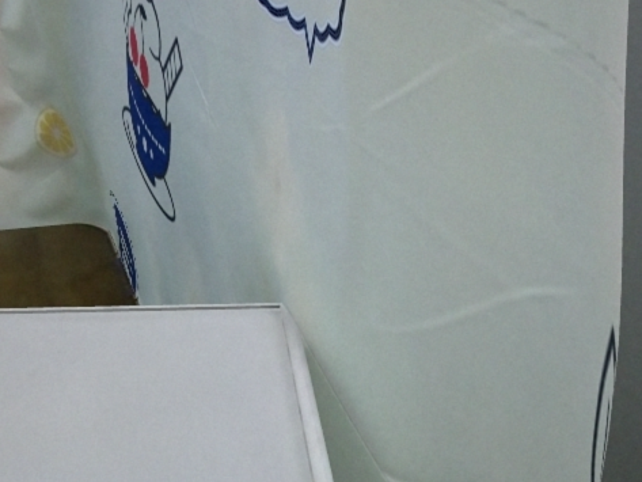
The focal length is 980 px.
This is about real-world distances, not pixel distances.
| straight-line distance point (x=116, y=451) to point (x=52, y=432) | 1.2 in |
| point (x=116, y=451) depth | 15.8 in |
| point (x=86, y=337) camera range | 19.1 in |
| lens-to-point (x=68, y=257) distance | 43.6 in |
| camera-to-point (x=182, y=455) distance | 15.7 in |
